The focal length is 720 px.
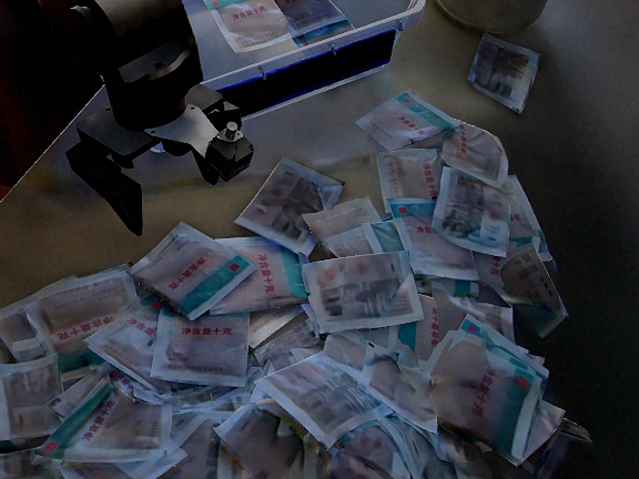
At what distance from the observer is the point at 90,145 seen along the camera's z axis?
22.20 inches

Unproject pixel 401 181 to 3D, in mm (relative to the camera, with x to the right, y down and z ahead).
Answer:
(90, -64, 798)

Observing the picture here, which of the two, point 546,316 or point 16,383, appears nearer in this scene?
point 16,383

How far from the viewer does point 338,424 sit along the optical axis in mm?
573

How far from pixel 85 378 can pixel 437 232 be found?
37.5cm

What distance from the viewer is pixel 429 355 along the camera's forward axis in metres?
0.685

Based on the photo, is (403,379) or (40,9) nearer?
(403,379)

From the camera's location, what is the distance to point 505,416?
0.652 m

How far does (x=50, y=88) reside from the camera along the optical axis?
4.033 ft

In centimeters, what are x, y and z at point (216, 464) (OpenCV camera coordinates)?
(-8.2, 17.9, 57.8)

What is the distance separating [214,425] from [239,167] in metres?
0.221

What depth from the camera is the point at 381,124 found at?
836 millimetres

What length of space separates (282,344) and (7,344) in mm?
240

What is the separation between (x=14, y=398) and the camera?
1.931 feet

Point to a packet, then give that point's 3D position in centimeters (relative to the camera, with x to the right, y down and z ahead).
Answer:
(438, 250), at (12.3, 1.1, 74.5)

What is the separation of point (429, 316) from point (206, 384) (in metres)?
0.224

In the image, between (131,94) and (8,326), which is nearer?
(131,94)

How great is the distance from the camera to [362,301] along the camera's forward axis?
68.9cm
